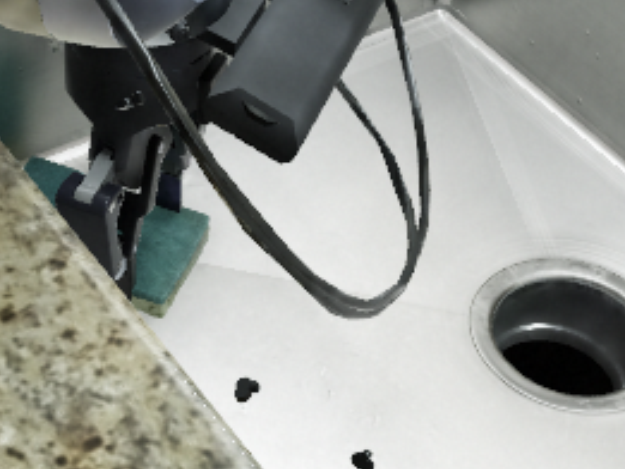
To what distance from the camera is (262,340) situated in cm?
74.1

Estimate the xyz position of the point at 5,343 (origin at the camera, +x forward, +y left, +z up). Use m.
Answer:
(0.519, 0.117, -0.042)

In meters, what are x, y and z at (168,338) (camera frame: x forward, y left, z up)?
(0.734, 0.077, -0.056)

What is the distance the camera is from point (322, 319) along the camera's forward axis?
0.758 metres

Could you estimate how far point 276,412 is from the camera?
707 mm

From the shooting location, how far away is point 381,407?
0.718 metres

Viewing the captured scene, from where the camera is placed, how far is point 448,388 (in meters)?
0.734

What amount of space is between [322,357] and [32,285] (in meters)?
0.233

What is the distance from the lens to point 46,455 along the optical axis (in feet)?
1.589

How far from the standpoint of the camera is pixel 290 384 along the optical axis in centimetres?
72.2

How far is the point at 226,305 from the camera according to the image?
75.7 cm

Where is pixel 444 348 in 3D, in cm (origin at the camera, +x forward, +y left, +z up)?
(75.4, -7.2, -6.2)

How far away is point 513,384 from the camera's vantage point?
2.430 feet
